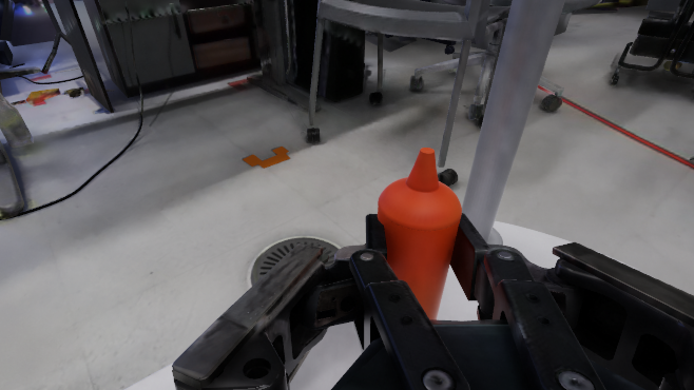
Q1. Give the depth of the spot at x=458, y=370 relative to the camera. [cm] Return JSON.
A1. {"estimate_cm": 7.5}

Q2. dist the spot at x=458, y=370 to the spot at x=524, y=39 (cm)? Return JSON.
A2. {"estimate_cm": 18.8}

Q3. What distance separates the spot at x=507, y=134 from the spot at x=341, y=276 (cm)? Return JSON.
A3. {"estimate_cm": 16.2}

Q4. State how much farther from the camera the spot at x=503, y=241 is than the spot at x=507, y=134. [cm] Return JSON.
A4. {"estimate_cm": 6.4}

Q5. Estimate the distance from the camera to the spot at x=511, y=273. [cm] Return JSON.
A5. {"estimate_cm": 11.5}

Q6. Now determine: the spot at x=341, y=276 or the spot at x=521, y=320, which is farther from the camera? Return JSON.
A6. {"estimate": "spot at x=341, y=276"}

